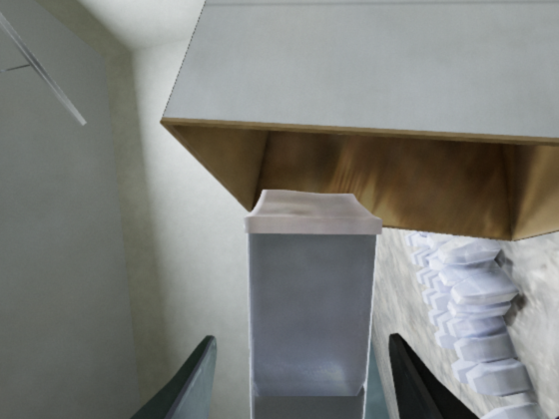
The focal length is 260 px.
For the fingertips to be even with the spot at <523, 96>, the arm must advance 0.045 metres.
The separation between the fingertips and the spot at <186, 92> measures 0.181 metres.
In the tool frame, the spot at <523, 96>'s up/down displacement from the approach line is 0.136 metres up.
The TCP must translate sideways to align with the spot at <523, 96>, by 0.130 metres to the right.
